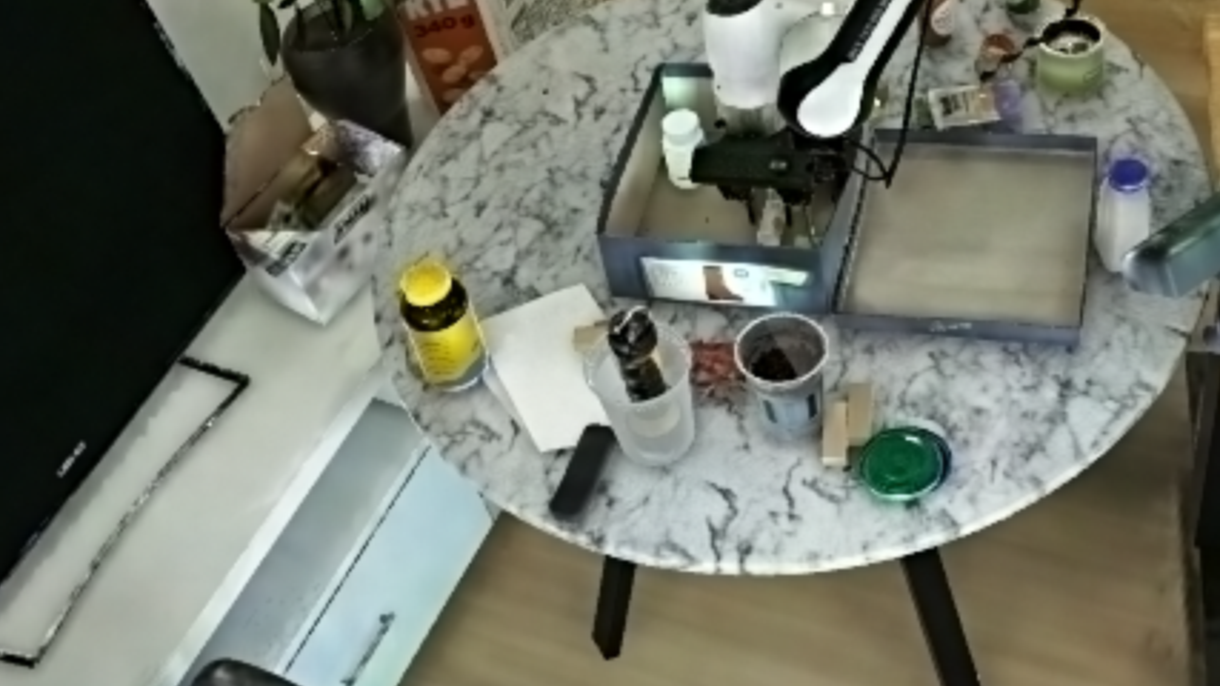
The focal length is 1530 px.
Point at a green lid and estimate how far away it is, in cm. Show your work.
Location: (881, 461)
Opposite edges: (857, 464), (942, 464)
Apparent span = 942 − 857 = 85 px
Physical span ≈ 8.9 cm
Depth = focal length × physical span ÷ apparent span = 1530 × 8.9 ÷ 85 = 160.2 cm
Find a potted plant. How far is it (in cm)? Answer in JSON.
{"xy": [350, 50], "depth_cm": 216.7}
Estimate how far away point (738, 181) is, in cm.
172.0
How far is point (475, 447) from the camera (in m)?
1.782
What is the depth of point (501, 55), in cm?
307.9
